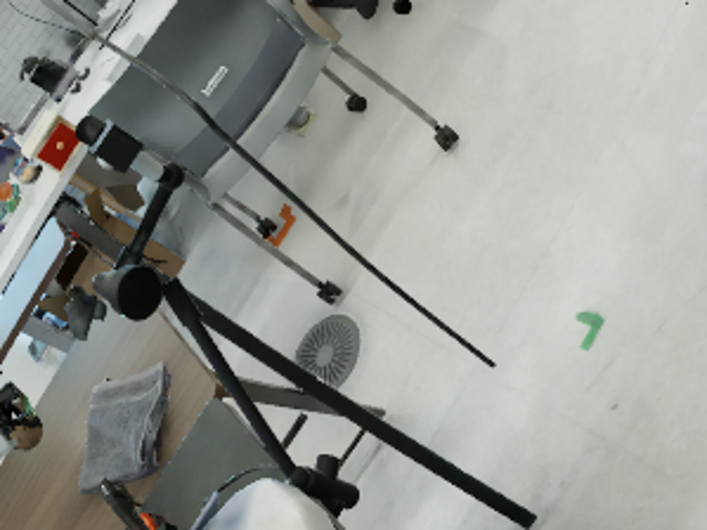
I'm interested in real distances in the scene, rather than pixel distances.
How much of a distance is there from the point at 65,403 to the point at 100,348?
11.5 cm

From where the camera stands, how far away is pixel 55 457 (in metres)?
1.145

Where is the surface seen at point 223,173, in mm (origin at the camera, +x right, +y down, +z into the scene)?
(-299, -209, 1748)

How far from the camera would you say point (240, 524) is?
0.613 metres

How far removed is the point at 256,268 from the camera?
233.0 centimetres

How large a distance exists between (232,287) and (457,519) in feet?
3.837

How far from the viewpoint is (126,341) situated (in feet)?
3.779

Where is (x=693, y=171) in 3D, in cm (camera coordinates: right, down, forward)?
(68.3, -17.9, 143.5)

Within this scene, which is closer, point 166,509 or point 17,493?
point 166,509

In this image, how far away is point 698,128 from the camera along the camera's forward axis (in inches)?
57.80

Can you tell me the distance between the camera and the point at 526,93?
187.7 centimetres

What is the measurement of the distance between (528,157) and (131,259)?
52.19 inches

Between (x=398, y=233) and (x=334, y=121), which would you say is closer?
(x=398, y=233)

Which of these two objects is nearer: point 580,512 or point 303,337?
point 580,512

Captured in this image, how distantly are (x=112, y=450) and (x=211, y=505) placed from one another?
0.441m

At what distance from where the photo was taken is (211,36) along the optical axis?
160.6 centimetres

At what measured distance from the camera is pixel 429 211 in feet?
6.308

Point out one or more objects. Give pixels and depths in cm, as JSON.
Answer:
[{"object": "chair", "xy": [230, 17], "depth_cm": 162.9}, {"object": "grey towel", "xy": [114, 457], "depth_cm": 99.7}]
